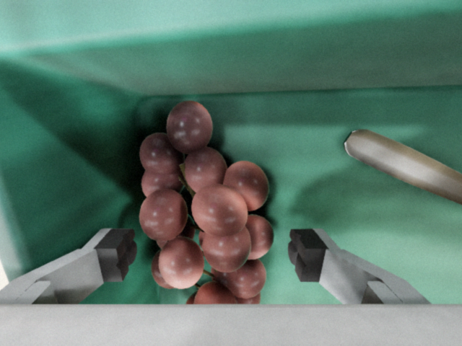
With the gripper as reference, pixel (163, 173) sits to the left.
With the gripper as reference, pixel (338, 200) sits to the right.
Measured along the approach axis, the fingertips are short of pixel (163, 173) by 0.009m.
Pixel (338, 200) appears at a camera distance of 0.104m.
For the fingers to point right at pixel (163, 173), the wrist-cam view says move up.
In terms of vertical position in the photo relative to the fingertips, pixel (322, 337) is further down.
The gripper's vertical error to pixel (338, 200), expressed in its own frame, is 0.018m up.
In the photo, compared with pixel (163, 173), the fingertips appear lower.
